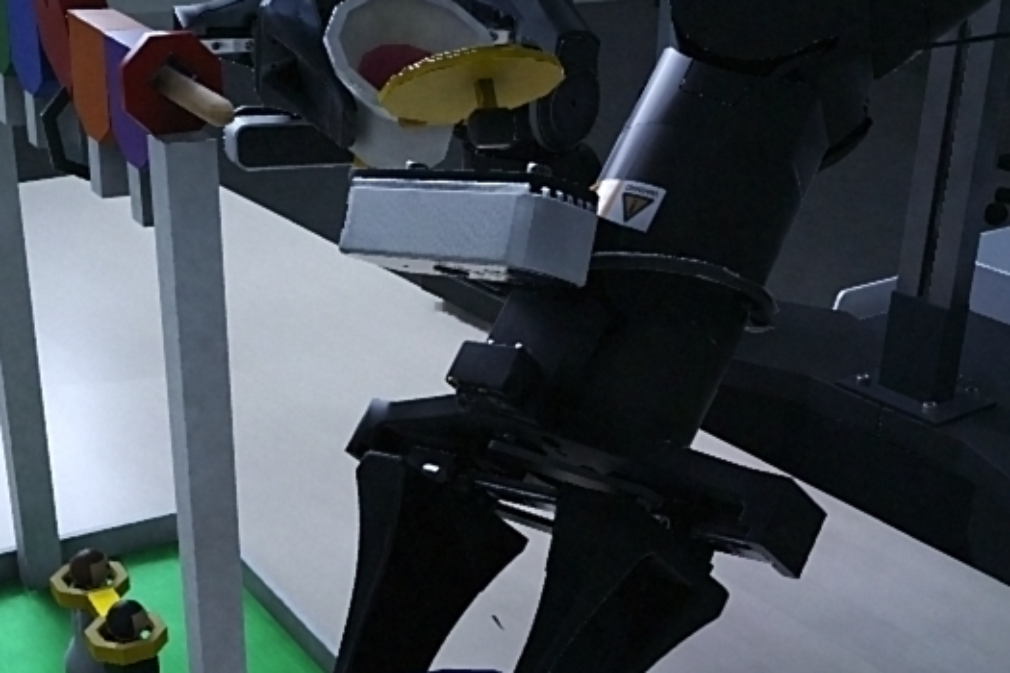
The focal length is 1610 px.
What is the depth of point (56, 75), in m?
0.544
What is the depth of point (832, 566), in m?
0.822
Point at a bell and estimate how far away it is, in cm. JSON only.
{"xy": [368, 37], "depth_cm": 70.5}
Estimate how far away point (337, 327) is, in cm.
107.0
